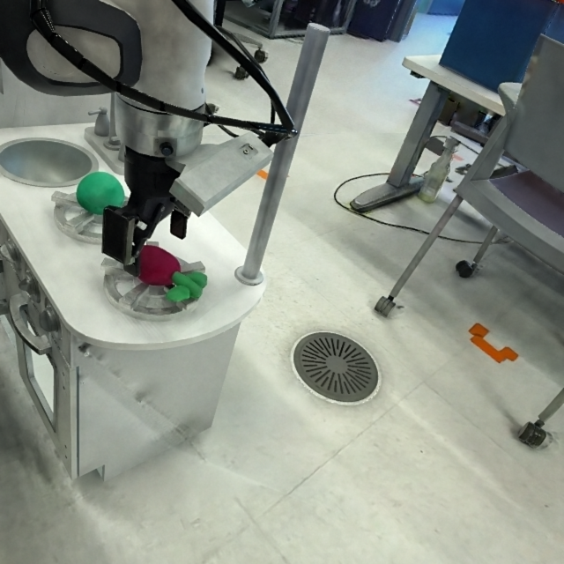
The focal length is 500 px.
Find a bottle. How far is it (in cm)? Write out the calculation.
Pixel: (430, 181)
Opposite edges: (424, 200), (455, 138)
Size in pixels = sqrt((455 - 424)**2 + (200 - 138)**2) = 69 px
Real size ~ 28.3 cm
Distance from the camera = focal length * real size / size in pixels = 500 * 28.3 / 69 = 205.1 cm
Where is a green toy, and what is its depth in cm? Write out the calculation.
Pixel: (107, 189)
Opposite edges: (77, 201), (121, 183)
Size in pixels = sqrt((121 - 77)**2 + (201 - 183)**2) = 48 px
Real size ~ 6.7 cm
Distance from the camera = focal length * real size / size in pixels = 500 * 6.7 / 48 = 69.8 cm
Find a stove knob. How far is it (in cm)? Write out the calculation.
Pixel: (49, 321)
Opposite edges: (43, 308), (51, 331)
Size in pixels = sqrt((51 - 43)**2 + (331 - 308)**2) = 24 px
Real size ~ 3.2 cm
Distance from the camera = focal length * real size / size in pixels = 500 * 3.2 / 24 = 66.7 cm
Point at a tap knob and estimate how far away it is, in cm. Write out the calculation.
Pixel: (100, 130)
Opposite edges: (97, 110), (105, 136)
Size in pixels = sqrt((105 - 97)**2 + (136 - 110)**2) = 27 px
Real size ~ 4.9 cm
Distance from the camera = focal length * real size / size in pixels = 500 * 4.9 / 27 = 90.7 cm
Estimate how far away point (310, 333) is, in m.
1.359
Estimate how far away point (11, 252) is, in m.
0.726
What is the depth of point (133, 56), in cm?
41.5
